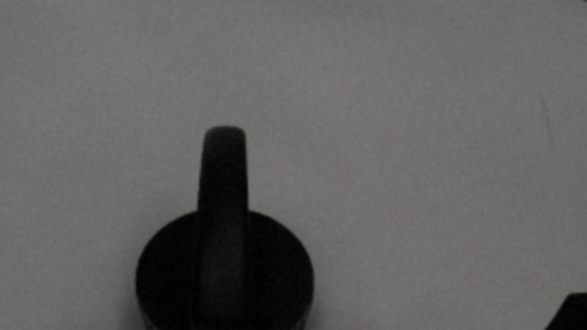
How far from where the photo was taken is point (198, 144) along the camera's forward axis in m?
0.275

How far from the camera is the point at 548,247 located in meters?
0.238

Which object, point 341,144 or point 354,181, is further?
point 341,144

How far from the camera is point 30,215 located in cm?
21.7

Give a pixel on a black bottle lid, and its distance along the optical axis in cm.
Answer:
(237, 297), 12.4 cm

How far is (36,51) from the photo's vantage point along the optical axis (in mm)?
355

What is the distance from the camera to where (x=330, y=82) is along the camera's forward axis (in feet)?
1.136

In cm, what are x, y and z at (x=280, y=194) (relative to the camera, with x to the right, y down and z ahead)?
(-0.9, 1.5, 24.7)

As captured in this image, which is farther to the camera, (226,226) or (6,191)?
(6,191)

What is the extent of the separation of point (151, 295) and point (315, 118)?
0.175 meters

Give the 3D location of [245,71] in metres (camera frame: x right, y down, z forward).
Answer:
(-0.040, -0.071, 0.351)

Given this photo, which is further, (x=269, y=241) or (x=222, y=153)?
(x=269, y=241)

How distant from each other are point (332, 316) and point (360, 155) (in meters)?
0.111

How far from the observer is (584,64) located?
15.56 inches

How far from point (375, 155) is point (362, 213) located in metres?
0.051

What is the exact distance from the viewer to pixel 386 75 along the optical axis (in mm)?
361

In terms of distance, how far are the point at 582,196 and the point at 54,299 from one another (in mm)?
264

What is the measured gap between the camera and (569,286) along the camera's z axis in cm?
22.1
